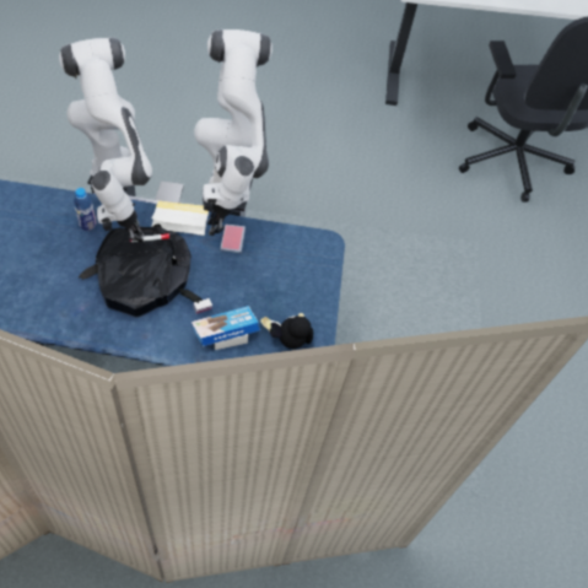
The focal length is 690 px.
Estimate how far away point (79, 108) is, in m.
2.588
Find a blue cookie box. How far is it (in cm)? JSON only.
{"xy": [226, 324], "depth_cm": 239.6}
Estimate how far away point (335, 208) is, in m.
3.795
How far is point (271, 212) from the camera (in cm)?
377.9
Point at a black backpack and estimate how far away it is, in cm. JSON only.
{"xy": [131, 291], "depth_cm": 250.4}
